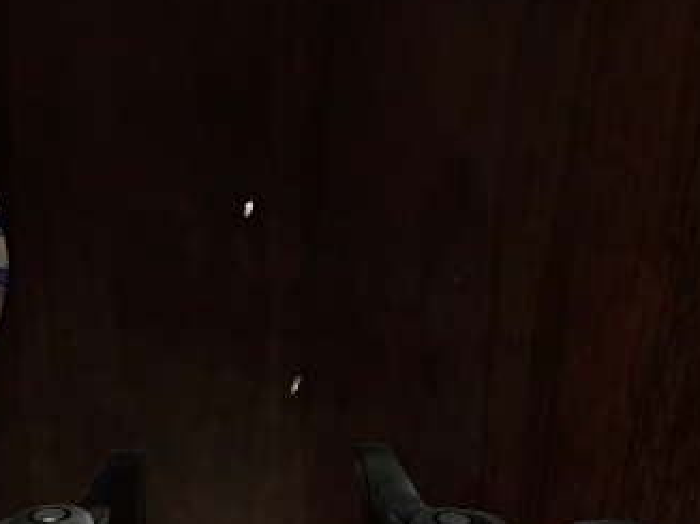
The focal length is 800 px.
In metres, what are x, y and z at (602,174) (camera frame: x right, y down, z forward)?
(0.072, -0.026, 0.241)

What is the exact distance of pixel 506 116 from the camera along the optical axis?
23.2 centimetres

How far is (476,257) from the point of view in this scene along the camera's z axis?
24.3cm

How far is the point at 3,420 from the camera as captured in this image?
23.8cm

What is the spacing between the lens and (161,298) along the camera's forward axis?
23.4 cm

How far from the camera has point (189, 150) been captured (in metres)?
0.223

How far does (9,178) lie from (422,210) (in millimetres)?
120

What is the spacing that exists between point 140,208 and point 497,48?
110 millimetres

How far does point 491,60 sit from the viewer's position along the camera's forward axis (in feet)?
0.746

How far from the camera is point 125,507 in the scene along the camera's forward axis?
0.128 metres

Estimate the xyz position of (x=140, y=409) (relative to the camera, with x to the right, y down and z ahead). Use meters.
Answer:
(-0.065, 0.046, 0.242)

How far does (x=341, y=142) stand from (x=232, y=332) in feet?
0.215

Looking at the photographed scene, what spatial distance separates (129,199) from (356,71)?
7.4 centimetres

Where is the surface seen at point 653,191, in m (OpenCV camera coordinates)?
(0.087, -0.021, 0.244)

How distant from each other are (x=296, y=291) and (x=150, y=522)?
0.090 m

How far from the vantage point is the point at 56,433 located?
0.241 metres

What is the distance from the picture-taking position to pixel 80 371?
23.7 cm
